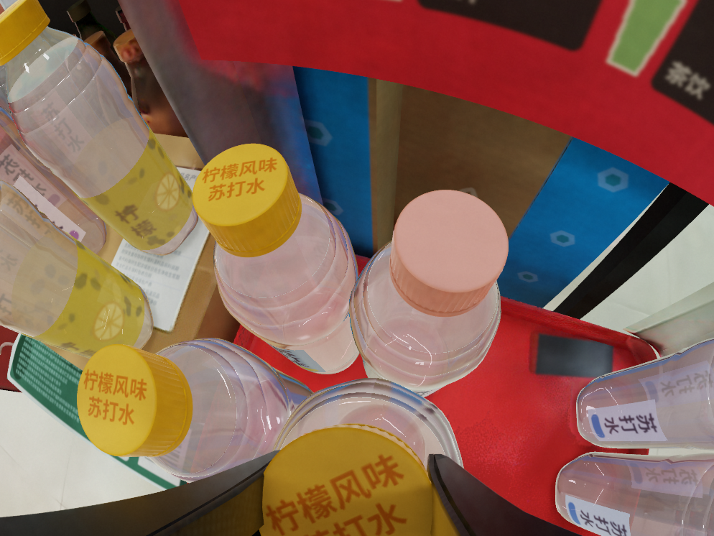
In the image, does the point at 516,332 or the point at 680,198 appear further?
the point at 516,332

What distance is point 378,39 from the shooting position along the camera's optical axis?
9.1 centimetres

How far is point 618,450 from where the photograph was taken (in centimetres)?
22.6

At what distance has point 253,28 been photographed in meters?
0.099

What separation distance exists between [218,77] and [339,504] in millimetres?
163

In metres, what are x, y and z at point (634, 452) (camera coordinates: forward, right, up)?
(0.217, 0.227, -0.151)

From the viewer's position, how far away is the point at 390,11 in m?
0.082

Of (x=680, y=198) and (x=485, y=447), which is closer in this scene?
(x=680, y=198)

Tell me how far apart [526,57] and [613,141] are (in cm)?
3.8

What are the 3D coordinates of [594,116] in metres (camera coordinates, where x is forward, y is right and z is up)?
(0.084, 0.066, 0.044)

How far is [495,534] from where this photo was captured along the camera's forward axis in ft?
0.098

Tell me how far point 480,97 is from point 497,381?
22.5 cm

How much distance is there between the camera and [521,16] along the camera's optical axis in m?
0.070

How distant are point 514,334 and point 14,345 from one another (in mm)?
570

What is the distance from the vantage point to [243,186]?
0.330ft

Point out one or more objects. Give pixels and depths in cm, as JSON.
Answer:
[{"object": "yellow cap bottle", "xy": [67, 116], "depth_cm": 12.5}]

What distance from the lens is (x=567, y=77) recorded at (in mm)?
78
